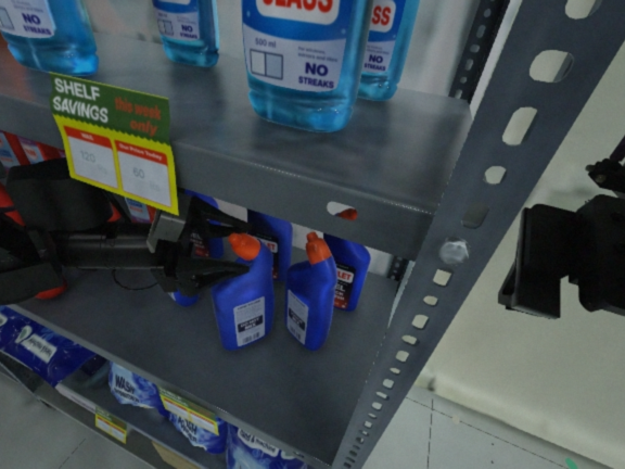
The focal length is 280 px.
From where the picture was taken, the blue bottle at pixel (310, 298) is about 40.9 cm away.
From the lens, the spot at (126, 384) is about 68.4 cm away.
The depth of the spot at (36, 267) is 29.7 cm.
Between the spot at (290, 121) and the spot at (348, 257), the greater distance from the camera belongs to the spot at (348, 257).
